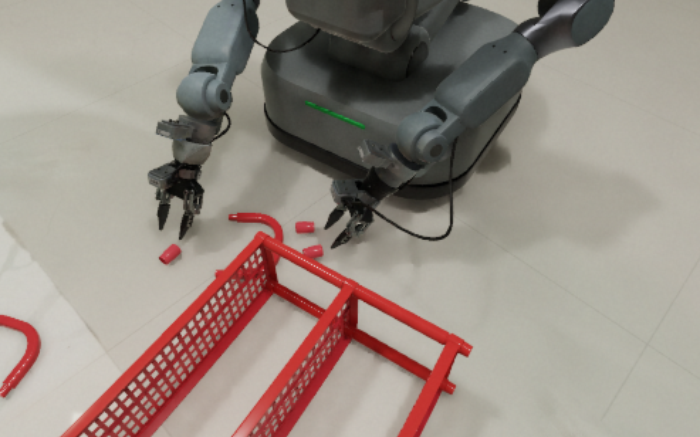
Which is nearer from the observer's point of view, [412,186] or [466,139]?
[466,139]

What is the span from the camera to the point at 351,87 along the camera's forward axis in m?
1.087

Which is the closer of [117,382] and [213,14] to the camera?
[117,382]

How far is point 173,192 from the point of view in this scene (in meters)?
1.044

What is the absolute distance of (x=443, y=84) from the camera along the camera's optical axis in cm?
90.9

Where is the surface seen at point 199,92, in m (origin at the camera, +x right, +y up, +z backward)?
(-0.287, 0.240, -0.955)

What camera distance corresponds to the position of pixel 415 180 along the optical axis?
1117mm

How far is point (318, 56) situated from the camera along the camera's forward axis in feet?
3.794

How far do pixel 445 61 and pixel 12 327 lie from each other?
3.449 feet

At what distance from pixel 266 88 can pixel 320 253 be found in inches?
16.88

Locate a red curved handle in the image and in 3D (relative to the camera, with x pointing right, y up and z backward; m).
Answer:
(30,355), at (-0.585, -0.251, -0.934)

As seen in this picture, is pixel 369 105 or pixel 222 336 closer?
pixel 222 336

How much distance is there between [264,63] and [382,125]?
0.355m

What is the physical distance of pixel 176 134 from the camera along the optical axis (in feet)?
3.084

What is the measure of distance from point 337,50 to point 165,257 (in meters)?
0.592

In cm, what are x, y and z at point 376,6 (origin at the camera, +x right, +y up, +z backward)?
(4.6, 36.3, -84.6)

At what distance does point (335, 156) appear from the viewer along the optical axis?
118.9 cm

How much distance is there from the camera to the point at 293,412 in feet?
2.898
